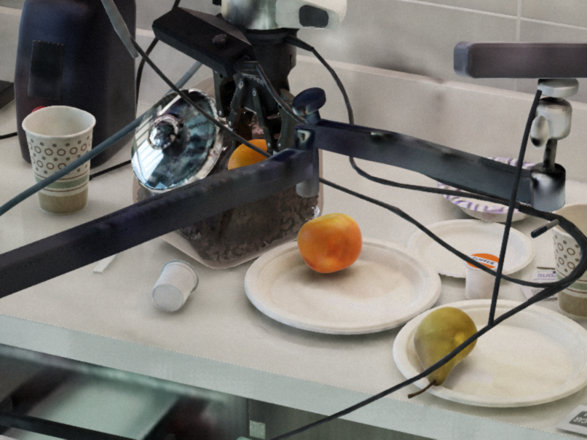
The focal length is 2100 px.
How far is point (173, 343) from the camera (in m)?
2.291
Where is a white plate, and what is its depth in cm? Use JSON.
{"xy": [339, 305], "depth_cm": 236.4}
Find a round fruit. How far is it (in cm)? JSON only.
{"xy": [330, 232], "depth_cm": 238.7}
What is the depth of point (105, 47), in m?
2.637
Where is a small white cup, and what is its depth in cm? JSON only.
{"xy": [180, 280], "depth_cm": 234.7}
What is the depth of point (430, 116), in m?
2.717
